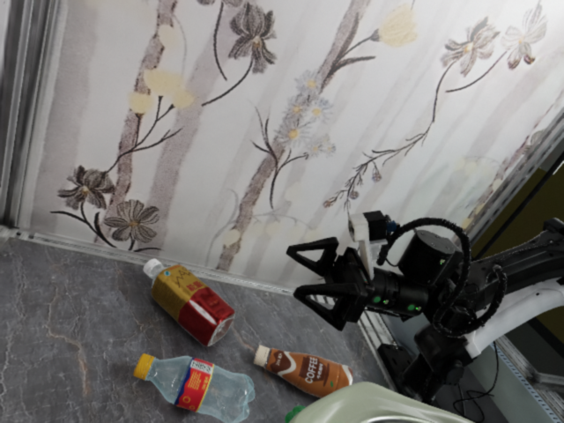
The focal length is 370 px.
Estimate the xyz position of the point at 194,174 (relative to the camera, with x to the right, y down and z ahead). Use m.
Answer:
(-0.173, -0.074, 0.726)

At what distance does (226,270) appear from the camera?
2.860 feet

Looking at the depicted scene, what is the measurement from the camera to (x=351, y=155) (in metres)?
0.79

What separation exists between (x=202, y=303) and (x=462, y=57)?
0.68 meters

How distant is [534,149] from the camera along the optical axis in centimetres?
87.4

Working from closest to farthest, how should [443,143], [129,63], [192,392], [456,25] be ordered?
[192,392] → [129,63] → [456,25] → [443,143]

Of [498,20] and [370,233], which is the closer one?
[370,233]

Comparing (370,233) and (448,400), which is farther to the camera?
(448,400)

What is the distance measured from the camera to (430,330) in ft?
2.18

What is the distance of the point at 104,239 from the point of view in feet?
2.49

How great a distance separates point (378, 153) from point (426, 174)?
145mm

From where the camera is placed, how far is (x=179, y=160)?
0.70 m

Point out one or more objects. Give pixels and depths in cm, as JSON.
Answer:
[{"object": "clear plastic bottle", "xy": [207, 382], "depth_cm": 47.8}]

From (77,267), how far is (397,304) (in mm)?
524

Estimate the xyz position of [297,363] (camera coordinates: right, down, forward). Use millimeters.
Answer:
(25, 245, 595)

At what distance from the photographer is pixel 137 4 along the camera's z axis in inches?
22.18

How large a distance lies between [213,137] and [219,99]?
7.4 centimetres

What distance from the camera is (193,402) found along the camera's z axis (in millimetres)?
472
